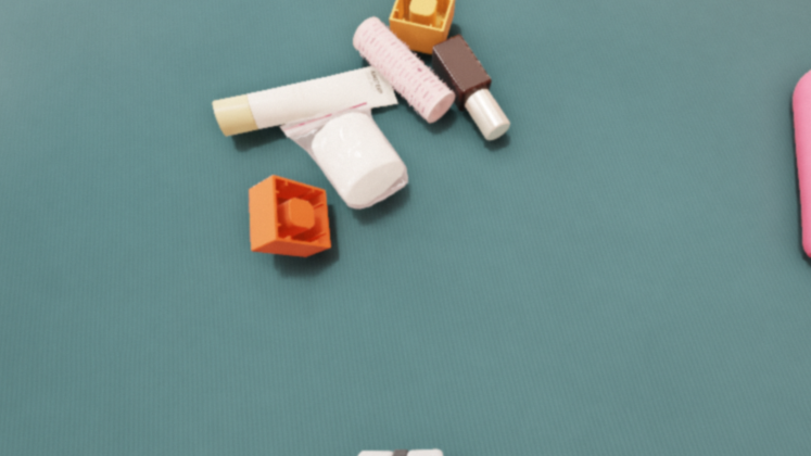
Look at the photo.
closer to viewer the brown nail polish bottle seen at [459, 76] vs the gauze roll seen at [369, 162]: The gauze roll
the orange building block seen at [288, 230] depth estimate: 7 inches
